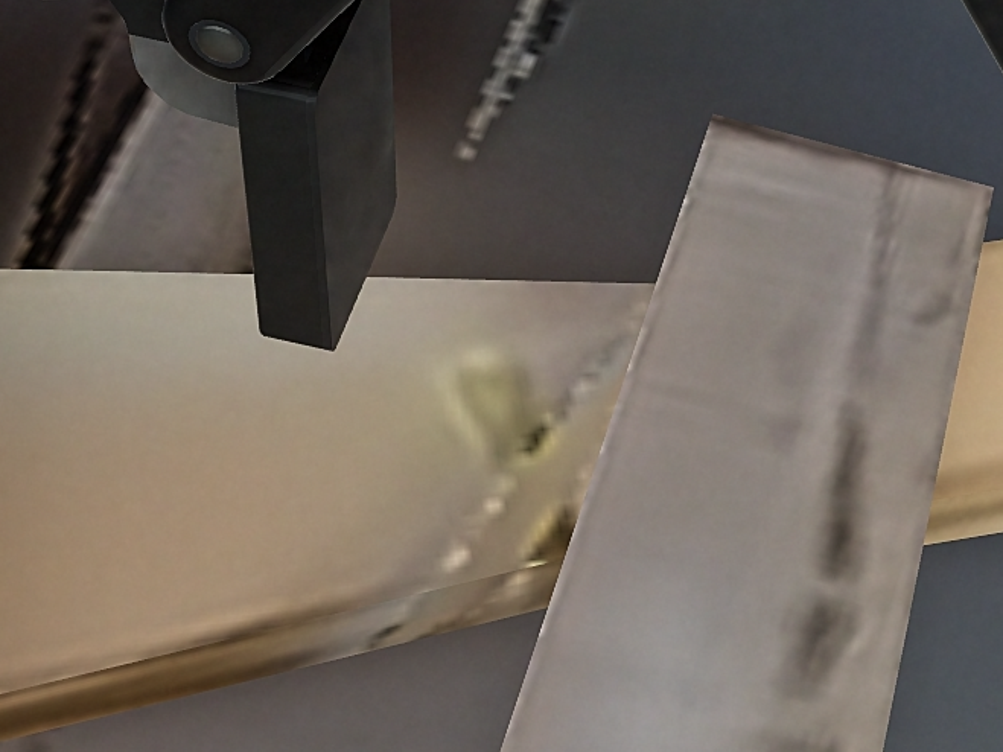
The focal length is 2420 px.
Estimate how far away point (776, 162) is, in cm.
37.9
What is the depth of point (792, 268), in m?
0.365
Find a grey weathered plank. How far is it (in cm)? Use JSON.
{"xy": [767, 375], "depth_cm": 35.2}
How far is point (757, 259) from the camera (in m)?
0.366
